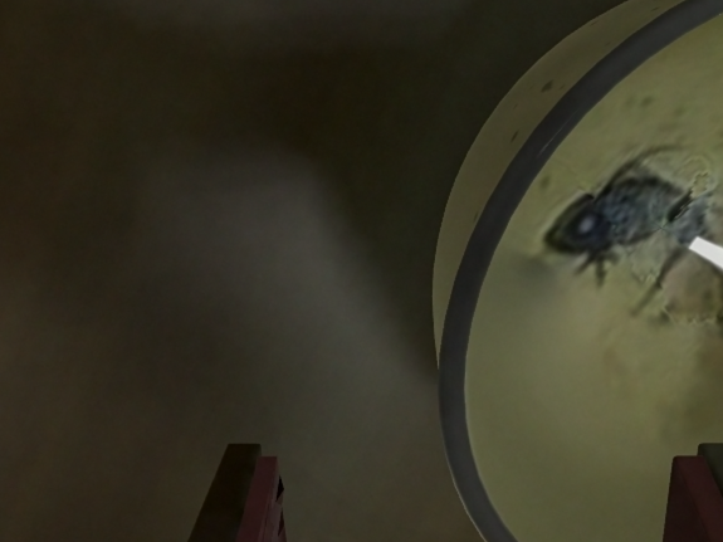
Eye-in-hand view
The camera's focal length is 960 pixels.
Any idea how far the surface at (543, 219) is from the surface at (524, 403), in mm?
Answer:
roughly 35 millimeters
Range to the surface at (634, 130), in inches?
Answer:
It's roughly 6.7 inches from the lens.
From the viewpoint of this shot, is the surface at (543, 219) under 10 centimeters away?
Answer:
nope
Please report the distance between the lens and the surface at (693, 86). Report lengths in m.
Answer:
Looks like 0.167 meters.
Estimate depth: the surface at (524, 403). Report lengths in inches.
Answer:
7.1 inches from the camera.
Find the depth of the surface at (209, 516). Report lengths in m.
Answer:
That's 0.093 meters.
